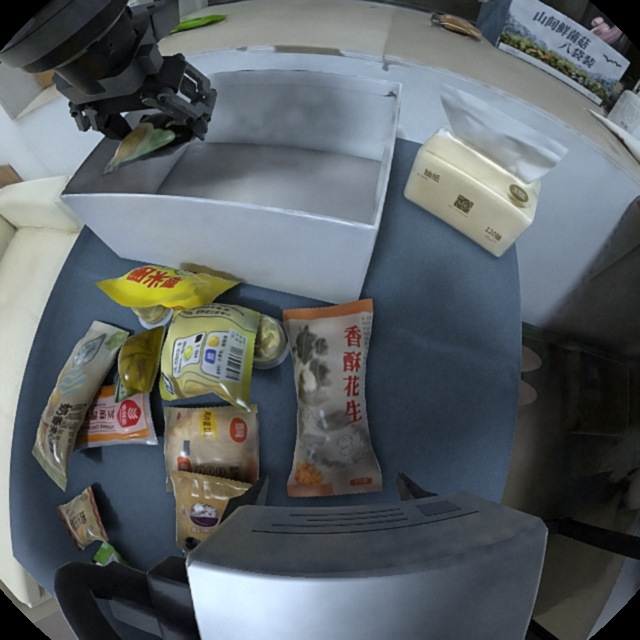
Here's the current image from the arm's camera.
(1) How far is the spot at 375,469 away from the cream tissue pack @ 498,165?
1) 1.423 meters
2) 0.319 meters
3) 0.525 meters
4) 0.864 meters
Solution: 2)
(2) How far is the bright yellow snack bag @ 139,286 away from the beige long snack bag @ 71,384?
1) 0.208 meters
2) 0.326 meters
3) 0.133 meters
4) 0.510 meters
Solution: 3)
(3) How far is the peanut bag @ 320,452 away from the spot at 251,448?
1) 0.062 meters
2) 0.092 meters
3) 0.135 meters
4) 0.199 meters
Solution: 1)
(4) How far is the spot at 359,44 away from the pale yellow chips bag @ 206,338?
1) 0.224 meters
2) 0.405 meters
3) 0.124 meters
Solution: 2)
